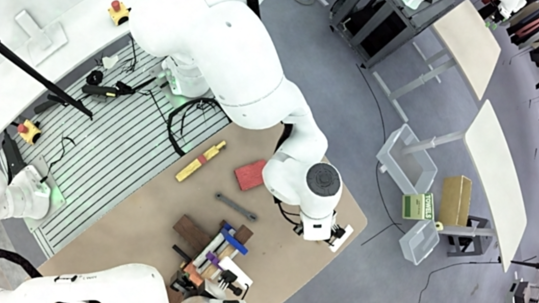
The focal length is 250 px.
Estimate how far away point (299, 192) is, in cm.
49.3
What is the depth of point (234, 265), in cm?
47.6
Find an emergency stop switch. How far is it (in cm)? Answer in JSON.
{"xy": [31, 137], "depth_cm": 80.2}
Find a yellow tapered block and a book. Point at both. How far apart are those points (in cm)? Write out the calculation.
Yellow tapered block: at (187, 172), depth ≈ 78.2 cm
Book: at (254, 178), depth ≈ 80.7 cm
Difference in the image plane ≈ 21.2 cm
Depth difference = 80.7 - 78.2 = 2.5 cm
Straight-line distance = √(difference in the image plane² + depth difference²) = √(21.2² + 2.5²) = 21.3 cm
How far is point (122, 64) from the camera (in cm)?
94.9
